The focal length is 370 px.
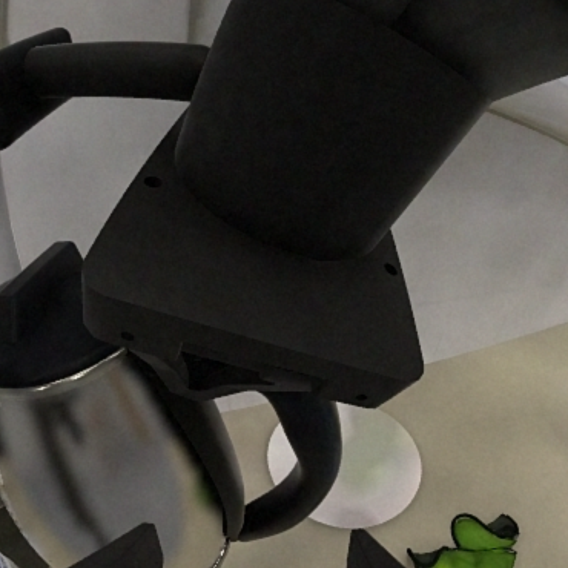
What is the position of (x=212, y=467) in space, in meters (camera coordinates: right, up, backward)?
(-0.037, -0.093, -0.170)

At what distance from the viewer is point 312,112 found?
0.174ft

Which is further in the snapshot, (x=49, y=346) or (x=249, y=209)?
(x=49, y=346)

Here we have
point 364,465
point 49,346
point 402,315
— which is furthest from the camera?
point 364,465

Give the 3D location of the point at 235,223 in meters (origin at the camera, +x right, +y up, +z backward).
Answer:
(-0.009, 0.012, -0.070)

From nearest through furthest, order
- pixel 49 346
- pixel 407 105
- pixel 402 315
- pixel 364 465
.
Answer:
pixel 407 105 → pixel 402 315 → pixel 49 346 → pixel 364 465

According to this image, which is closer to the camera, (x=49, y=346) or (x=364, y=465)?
(x=49, y=346)

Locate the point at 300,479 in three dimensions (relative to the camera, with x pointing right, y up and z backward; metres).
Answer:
(0.009, -0.108, -0.184)

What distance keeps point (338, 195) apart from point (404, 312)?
0.030m

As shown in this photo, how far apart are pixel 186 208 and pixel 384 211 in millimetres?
38

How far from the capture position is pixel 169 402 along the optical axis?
14.5 cm

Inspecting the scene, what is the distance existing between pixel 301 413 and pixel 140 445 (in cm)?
6.9

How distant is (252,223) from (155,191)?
0.068 ft

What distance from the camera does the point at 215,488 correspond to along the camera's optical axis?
0.587ft

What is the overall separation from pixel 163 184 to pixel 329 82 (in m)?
0.039

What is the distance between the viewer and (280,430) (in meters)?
0.621

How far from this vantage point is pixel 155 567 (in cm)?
6.5

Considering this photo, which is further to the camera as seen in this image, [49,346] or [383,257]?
[49,346]

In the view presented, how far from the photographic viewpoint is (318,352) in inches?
2.33

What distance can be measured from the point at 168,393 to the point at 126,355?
2.7 centimetres

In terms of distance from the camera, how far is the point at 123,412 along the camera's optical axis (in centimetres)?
12.5

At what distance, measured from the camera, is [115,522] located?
12.3 centimetres

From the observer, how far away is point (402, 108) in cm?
5.1
